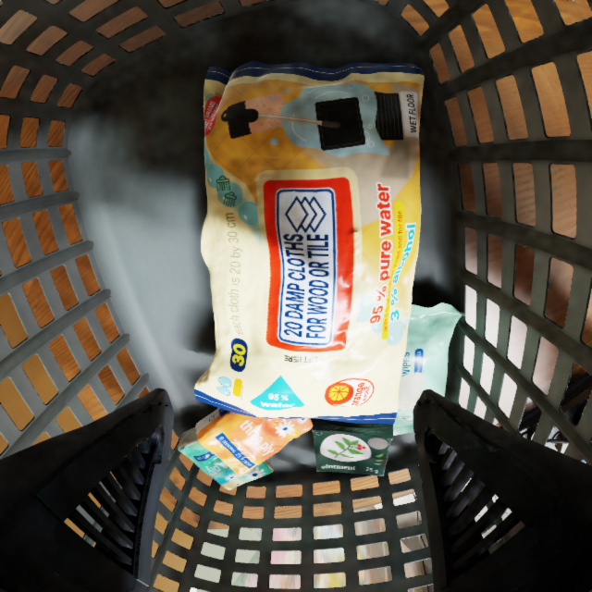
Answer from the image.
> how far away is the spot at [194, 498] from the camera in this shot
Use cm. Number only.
35.2
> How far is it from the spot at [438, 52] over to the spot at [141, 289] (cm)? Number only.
27.6
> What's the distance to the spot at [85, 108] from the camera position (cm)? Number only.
13.9
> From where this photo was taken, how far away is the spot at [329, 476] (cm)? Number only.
24.6
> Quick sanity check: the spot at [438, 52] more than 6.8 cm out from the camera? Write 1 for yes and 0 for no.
1
